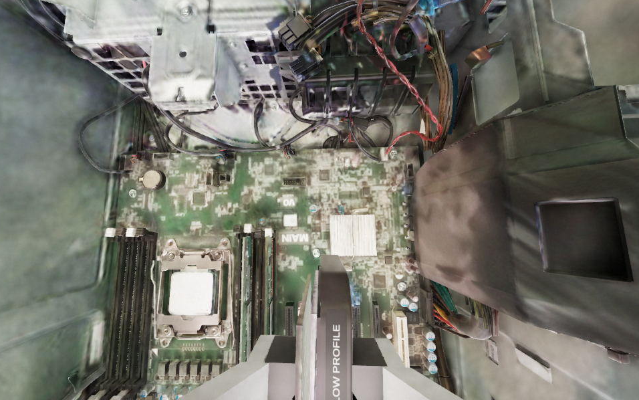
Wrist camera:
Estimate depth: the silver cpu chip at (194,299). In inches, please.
Estimated at 8.0 in.
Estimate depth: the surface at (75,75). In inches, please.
Estimated at 7.3 in.
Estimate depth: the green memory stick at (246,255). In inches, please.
Estimated at 7.5 in.
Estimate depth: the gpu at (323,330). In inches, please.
Estimated at 2.4 in.
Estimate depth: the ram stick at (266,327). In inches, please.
Estimated at 7.0 in.
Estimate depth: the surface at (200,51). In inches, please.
Estimated at 6.1 in.
